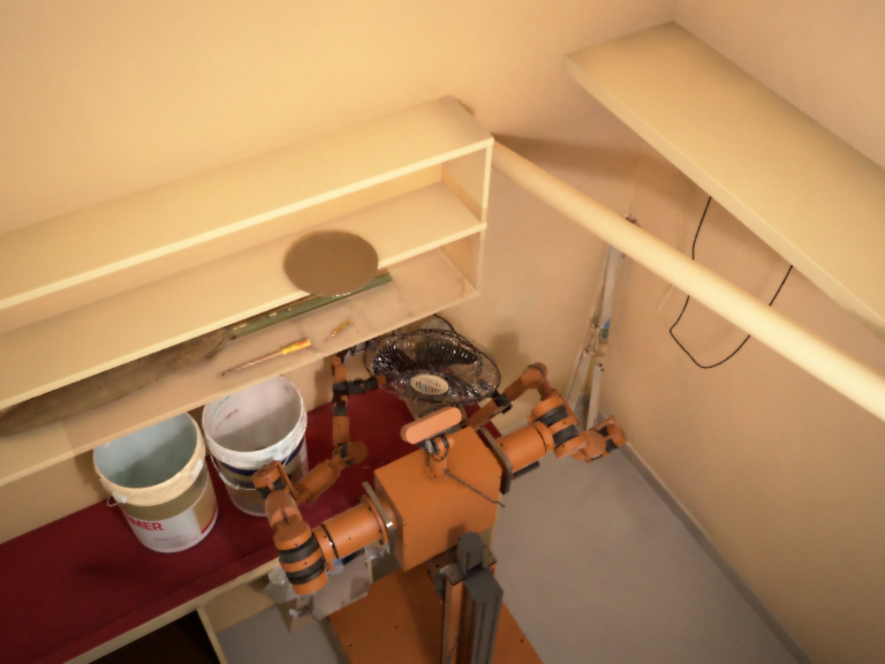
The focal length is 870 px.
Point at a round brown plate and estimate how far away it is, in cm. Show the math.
Location: (341, 268)
Edge pixels: (284, 263), (377, 263)
Size in the image = 377 − 284 = 93 px
True size ≈ 25.4 cm
Depth = focal length × true size ÷ size in the image = 870 × 25.4 ÷ 93 = 237.6 cm
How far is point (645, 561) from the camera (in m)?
3.634
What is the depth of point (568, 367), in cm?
388.2
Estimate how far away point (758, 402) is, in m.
3.016
